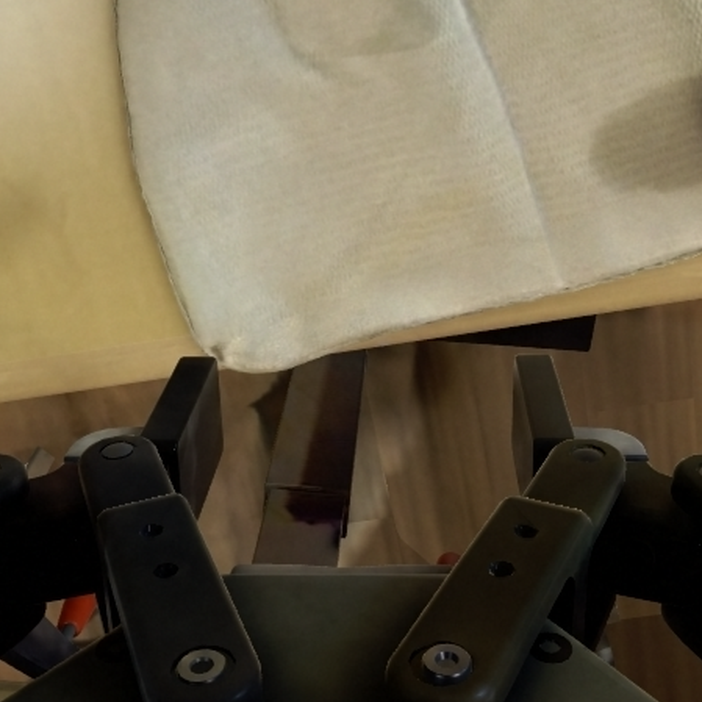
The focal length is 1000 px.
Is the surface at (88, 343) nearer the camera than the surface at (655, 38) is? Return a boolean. false
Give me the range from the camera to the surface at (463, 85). It's about 447 millimetres away.
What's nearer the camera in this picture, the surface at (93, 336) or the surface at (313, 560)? The surface at (93, 336), by the look of it.
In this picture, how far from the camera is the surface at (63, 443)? About 1489 millimetres from the camera.
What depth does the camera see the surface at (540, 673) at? Close to 114 millimetres.
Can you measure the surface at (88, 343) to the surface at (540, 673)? It's about 444 millimetres.
